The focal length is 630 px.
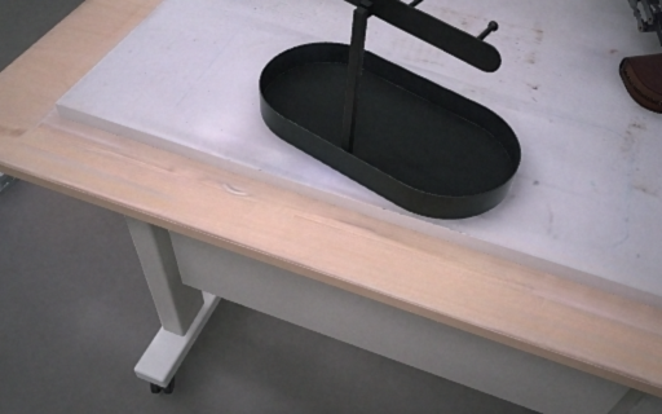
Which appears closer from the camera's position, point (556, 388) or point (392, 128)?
point (392, 128)

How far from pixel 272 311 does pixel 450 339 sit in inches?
11.38

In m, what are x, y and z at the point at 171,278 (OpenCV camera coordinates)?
(-0.252, 0.113, 1.002)

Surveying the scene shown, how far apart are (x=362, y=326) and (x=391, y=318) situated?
0.061m

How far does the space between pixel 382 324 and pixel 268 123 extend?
373mm

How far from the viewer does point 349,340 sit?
3.214ft

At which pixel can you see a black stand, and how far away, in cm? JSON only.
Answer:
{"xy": [391, 137], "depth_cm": 67.6}

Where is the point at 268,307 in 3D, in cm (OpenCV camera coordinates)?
(-9.9, 15.8, 99.8)

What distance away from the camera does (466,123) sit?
2.280 feet

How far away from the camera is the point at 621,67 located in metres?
0.765

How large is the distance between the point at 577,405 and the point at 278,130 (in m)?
0.570

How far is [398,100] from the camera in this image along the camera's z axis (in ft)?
2.352

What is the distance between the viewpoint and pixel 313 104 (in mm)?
707

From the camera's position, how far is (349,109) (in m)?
0.587

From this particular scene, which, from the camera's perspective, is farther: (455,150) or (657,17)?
(657,17)

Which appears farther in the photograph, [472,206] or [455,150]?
[455,150]

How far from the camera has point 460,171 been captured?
64.7cm

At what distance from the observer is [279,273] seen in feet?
2.991
